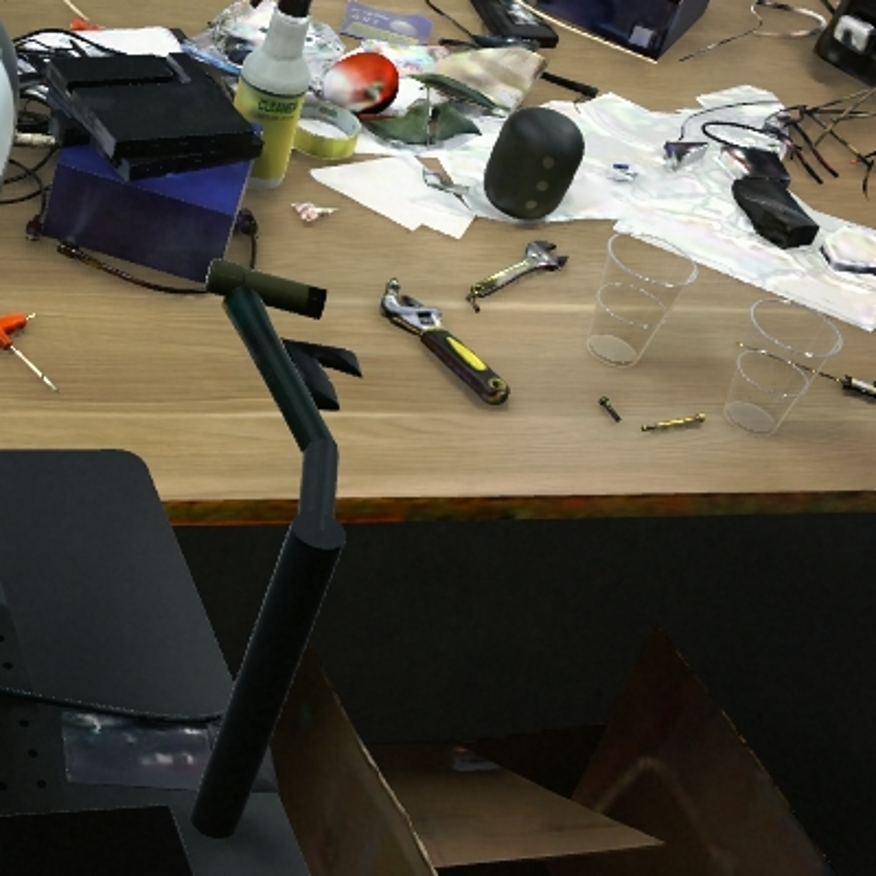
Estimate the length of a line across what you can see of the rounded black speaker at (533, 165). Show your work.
True span ≈ 11.6 cm
Endpoints: (530, 107), (537, 218)
Apparent span = √((537 - 530)² + (218 - 107)²) = 111 px
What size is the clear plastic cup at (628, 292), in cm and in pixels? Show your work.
True span ≈ 12.8 cm
Endpoints: (588, 350), (665, 241)
Apparent span = √((665 - 588)² + (350 - 241)²) = 133 px
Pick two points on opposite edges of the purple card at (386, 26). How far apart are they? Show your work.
True span ≈ 10.4 cm
Endpoints: (344, 17), (428, 36)
Apparent span = √((428 - 344)² + (36 - 17)²) = 86 px
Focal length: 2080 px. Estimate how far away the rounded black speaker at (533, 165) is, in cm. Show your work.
Depth = focal length · true span / apparent span = 2080 · 11.6 / 111 = 217.4 cm
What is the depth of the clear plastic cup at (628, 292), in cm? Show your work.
Depth = focal length · true span / apparent span = 2080 · 12.8 / 133 = 200.2 cm
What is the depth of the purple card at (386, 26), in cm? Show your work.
Depth = focal length · true span / apparent span = 2080 · 10.4 / 86 = 251.5 cm
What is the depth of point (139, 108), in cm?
195.6
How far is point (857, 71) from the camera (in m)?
2.696
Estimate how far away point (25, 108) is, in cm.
214.1
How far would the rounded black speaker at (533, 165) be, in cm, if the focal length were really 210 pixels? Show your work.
Depth = focal length · true span / apparent span = 210 · 11.6 / 111 = 21.9 cm
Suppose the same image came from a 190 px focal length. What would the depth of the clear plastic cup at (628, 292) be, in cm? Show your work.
Depth = focal length · true span / apparent span = 190 · 12.8 / 133 = 18.3 cm
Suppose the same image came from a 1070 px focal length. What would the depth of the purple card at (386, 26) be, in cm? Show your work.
Depth = focal length · true span / apparent span = 1070 · 10.4 / 86 = 129.4 cm
